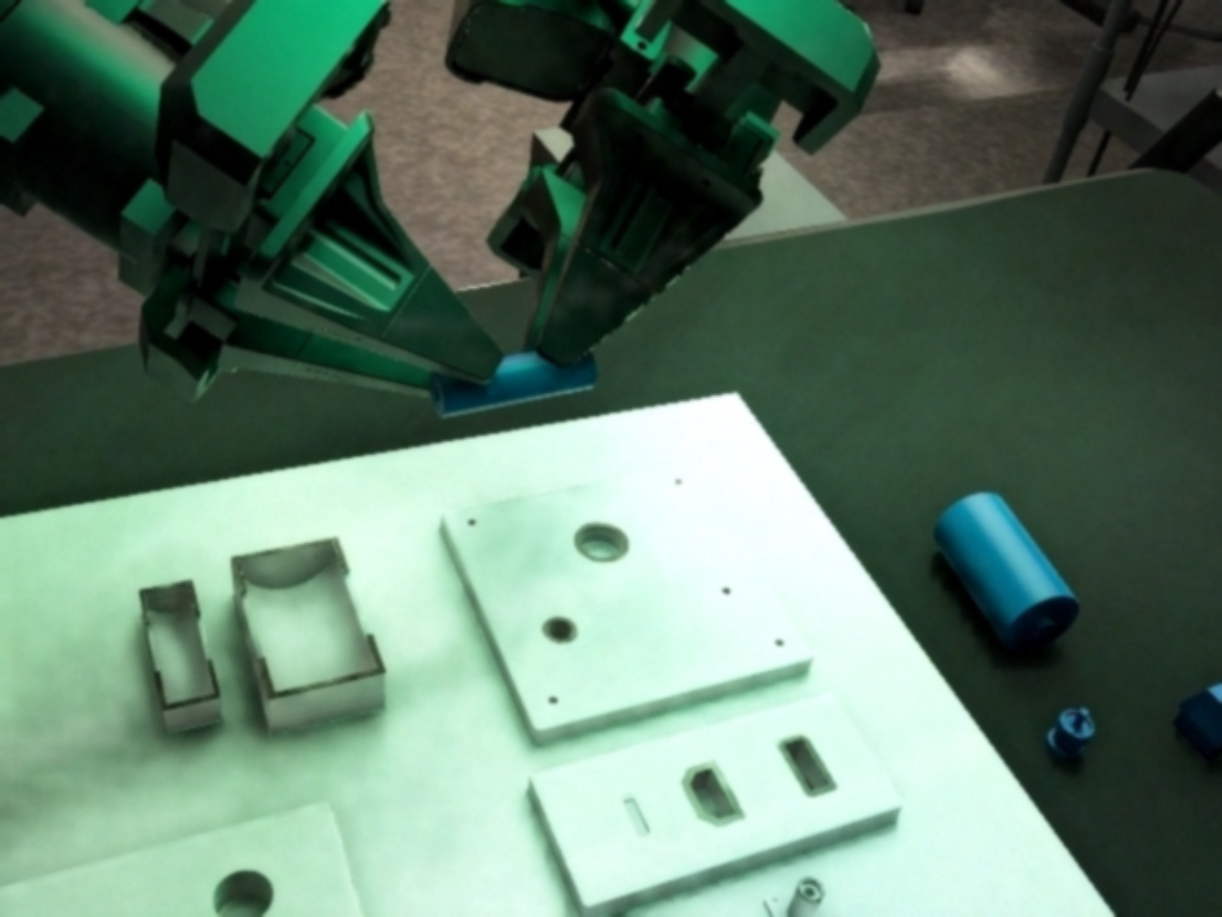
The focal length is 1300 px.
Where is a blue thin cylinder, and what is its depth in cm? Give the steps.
Pixel: (449, 402)
Edge pixels: (430, 396), (595, 363)
Apparent size = sqrt((595 - 430)^2 + (396 - 363)^2) = 168 px
True size ≈ 5.1 cm
Distance from the camera = focal length * true size / apparent size = 1300 * 5.1 / 168 = 39.5 cm
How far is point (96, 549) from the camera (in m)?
0.485
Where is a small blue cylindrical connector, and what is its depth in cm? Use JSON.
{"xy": [1075, 726], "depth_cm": 47.2}
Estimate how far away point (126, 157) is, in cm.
34.1
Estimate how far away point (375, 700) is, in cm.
44.3
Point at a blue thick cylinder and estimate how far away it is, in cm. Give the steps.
Pixel: (1012, 602)
Edge pixels: (954, 504), (1053, 640)
Apparent size = sqrt((1053 - 954)^2 + (640 - 504)^2) = 168 px
True size ≈ 6.6 cm
Distance from the camera = focal length * true size / apparent size = 1300 * 6.6 / 168 = 51.1 cm
